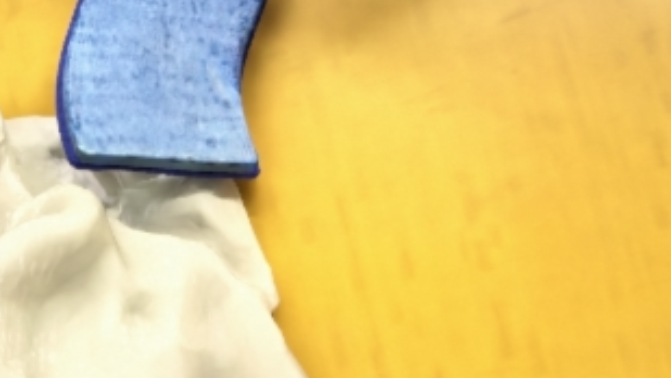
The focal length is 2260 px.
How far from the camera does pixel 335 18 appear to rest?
0.785 m

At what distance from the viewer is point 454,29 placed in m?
0.782

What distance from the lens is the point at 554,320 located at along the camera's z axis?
760mm

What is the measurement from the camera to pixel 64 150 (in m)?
0.771

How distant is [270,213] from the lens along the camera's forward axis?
2.534ft

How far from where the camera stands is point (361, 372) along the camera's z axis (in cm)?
76.0

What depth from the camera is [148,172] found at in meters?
0.757

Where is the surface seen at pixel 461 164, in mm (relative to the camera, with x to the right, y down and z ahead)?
(42, -9, 772)

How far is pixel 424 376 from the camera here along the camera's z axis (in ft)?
2.489

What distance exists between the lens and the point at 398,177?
2.535ft
